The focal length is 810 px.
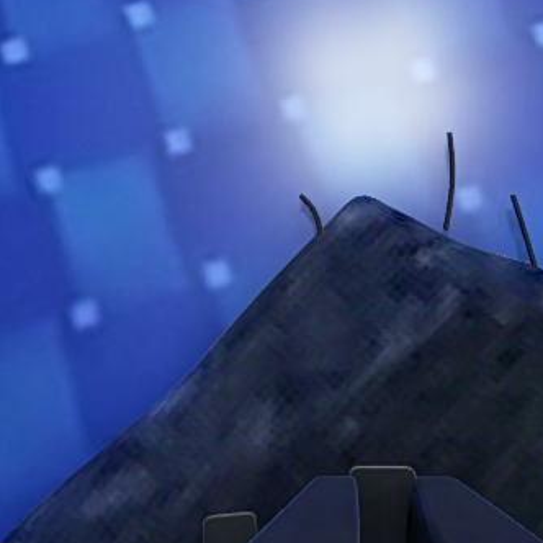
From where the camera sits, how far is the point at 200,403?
0.126m

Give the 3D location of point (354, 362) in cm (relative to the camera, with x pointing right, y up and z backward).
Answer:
(1.3, -1.4, -12.2)

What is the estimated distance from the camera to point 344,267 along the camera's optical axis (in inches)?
5.06

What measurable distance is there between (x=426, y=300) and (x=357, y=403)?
0.020 m

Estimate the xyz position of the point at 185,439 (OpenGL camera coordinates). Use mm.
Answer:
(-13, -26, -125)

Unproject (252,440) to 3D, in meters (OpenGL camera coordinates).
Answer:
(-0.003, -0.026, -0.122)

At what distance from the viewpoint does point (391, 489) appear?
0.083 metres

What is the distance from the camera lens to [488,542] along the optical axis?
0.062m

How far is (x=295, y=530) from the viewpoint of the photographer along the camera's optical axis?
0.214 ft

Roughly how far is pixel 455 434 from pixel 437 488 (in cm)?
4.3

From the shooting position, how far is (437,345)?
0.399 ft

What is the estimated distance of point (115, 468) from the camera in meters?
0.126

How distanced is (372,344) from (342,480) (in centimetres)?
4.7

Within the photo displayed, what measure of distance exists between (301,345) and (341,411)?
12mm

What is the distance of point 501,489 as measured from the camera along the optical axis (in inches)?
4.44

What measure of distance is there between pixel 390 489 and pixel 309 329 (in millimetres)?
46

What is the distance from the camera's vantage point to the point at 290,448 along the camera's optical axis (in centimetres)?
12.0
